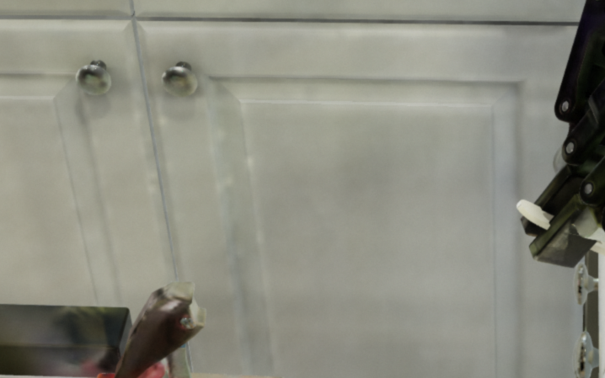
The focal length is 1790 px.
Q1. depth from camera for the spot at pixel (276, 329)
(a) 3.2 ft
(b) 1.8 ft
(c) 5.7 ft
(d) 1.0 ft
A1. c

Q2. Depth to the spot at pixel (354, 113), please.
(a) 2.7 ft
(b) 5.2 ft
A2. b

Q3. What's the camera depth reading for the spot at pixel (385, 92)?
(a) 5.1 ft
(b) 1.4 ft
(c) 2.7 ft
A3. a

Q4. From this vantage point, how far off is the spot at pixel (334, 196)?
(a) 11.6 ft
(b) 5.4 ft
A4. b

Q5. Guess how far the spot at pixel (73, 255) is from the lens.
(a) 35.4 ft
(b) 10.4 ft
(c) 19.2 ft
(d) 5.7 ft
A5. d

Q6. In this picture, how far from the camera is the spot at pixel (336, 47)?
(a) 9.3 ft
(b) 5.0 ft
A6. b

